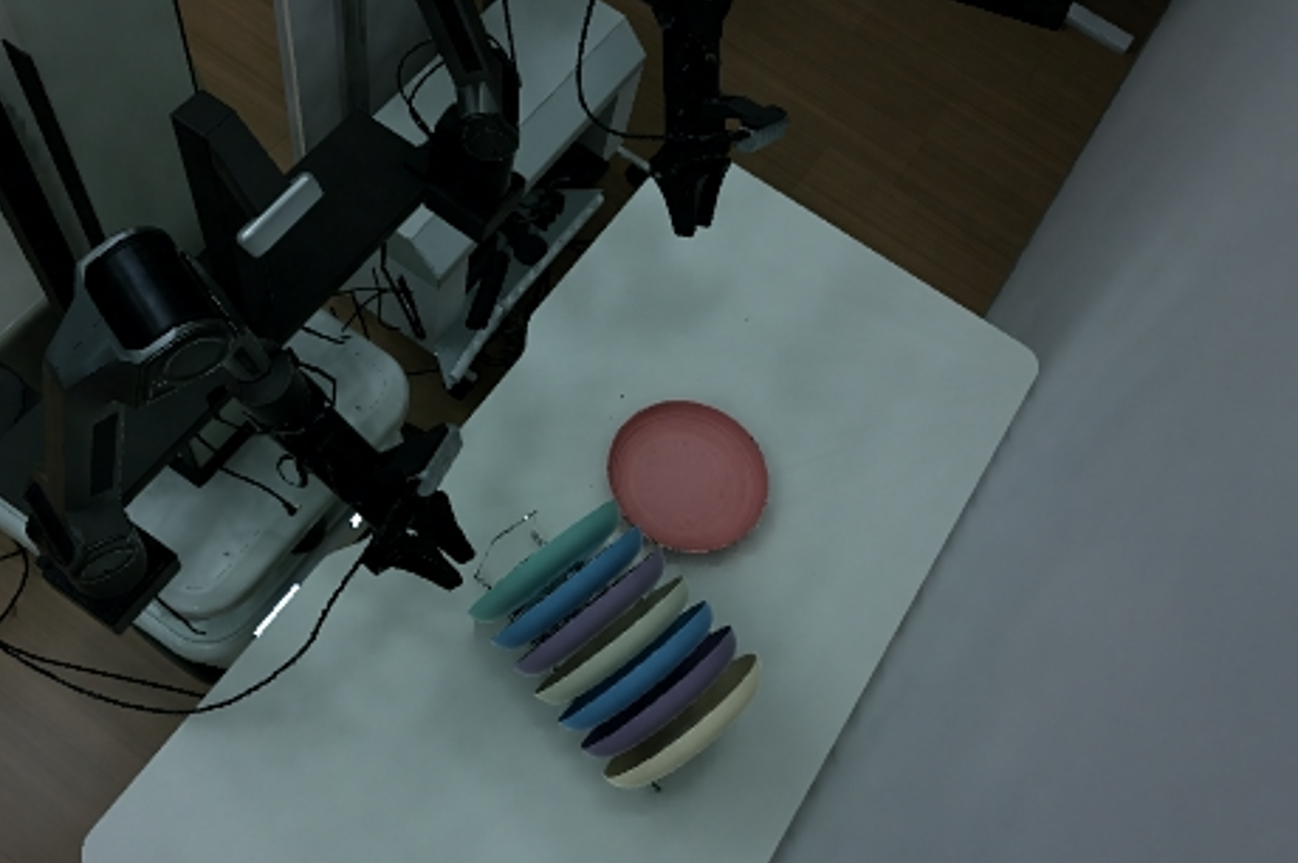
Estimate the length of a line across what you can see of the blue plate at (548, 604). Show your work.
True size: about 18.3 cm
Edge pixels: (503, 648), (643, 536)
Size in pixels = sqrt((643 - 503)^2 + (648 - 536)^2) = 179 px
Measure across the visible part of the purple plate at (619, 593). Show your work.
True size: about 18.3 cm
Edge pixels: (524, 673), (665, 561)
Size in pixels = sqrt((665 - 524)^2 + (673 - 561)^2) = 180 px
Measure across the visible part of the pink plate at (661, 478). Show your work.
True size: about 19.8 cm
Edge pixels: (607, 476), (766, 476)
Size in pixels = 766 - 607 = 159 px
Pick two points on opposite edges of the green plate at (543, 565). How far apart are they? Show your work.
True size: about 18.8 cm
Edge pixels: (474, 620), (620, 511)
Size in pixels = sqrt((620 - 474)^2 + (620 - 511)^2) = 182 px
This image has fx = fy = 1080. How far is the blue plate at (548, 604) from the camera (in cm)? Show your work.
Depth = focal length * true size / size in pixels = 1080 * 18.3 / 179 = 110.4 cm
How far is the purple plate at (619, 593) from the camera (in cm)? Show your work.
Depth = focal length * true size / size in pixels = 1080 * 18.3 / 180 = 109.8 cm
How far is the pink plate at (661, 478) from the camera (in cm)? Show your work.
Depth = focal length * true size / size in pixels = 1080 * 19.8 / 159 = 134.5 cm
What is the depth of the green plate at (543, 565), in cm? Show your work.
Depth = focal length * true size / size in pixels = 1080 * 18.8 / 182 = 111.6 cm
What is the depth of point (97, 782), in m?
1.795
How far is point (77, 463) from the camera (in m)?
0.817
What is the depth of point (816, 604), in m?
1.290
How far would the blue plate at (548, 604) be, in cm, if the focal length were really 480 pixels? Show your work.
Depth = focal length * true size / size in pixels = 480 * 18.3 / 179 = 49.1 cm
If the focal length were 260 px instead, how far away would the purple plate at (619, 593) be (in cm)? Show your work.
Depth = focal length * true size / size in pixels = 260 * 18.3 / 180 = 26.4 cm
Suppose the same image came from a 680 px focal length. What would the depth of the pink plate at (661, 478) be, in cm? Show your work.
Depth = focal length * true size / size in pixels = 680 * 19.8 / 159 = 84.7 cm
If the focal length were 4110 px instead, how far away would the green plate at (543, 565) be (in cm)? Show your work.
Depth = focal length * true size / size in pixels = 4110 * 18.8 / 182 = 424.5 cm
